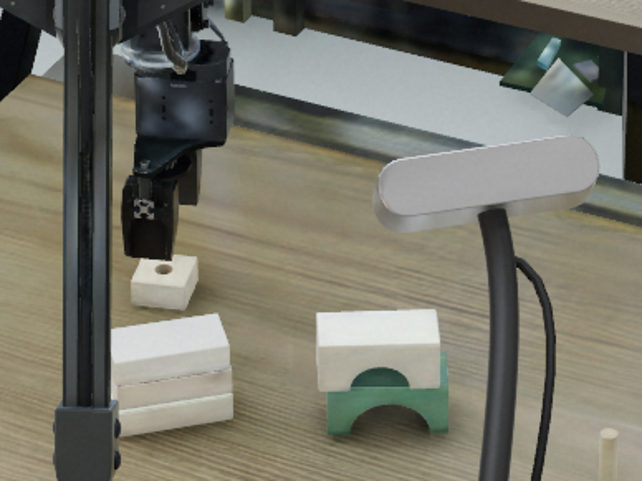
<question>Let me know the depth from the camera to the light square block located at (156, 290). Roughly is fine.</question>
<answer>About 2.2 m</answer>
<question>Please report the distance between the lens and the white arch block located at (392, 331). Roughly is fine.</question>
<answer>About 2.1 m</answer>
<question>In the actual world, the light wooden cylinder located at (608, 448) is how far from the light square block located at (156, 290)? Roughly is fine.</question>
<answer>About 0.3 m</answer>
